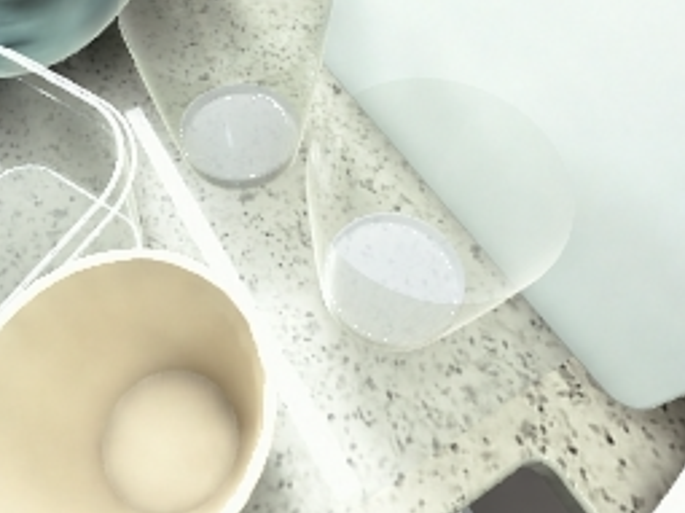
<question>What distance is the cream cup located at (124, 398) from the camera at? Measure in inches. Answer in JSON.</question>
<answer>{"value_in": 9.5}</answer>
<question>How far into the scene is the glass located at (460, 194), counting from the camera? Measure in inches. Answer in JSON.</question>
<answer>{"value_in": 10.2}</answer>
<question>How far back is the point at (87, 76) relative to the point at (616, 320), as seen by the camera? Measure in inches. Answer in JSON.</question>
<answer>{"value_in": 2.6}</answer>
